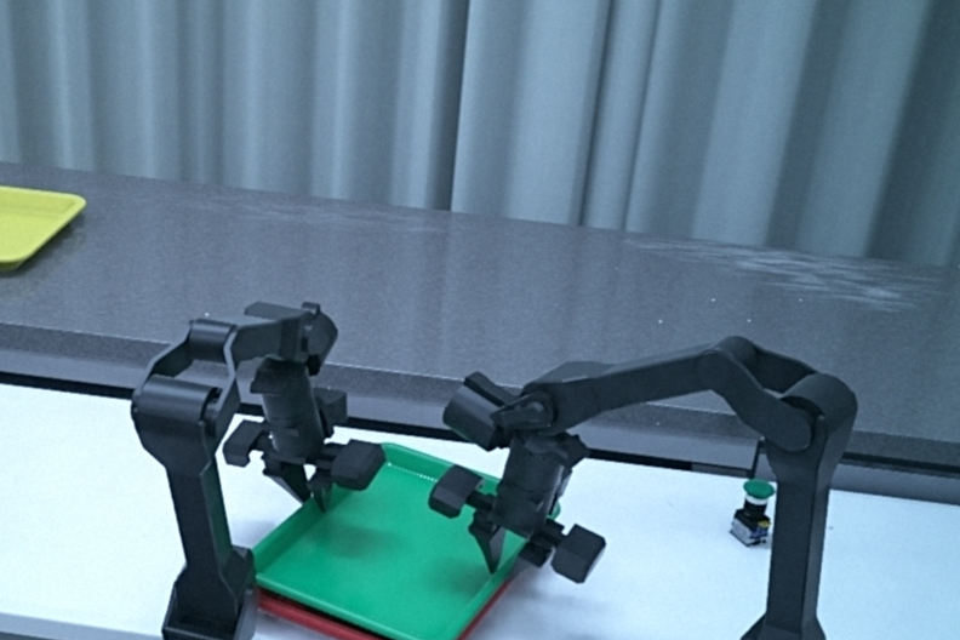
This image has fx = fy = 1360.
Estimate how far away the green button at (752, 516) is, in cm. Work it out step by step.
Physical size ~ 8.3 cm
Endpoints: (745, 545), (762, 480)
Size in pixels = sqrt((762 - 745)**2 + (545 - 480)**2) = 67 px
Distance from the camera = focal length * physical size / size in pixels = 1360 * 8.3 / 67 = 168.5 cm
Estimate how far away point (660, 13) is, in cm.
220.7
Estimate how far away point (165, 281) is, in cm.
204.5
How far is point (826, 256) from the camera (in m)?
2.264
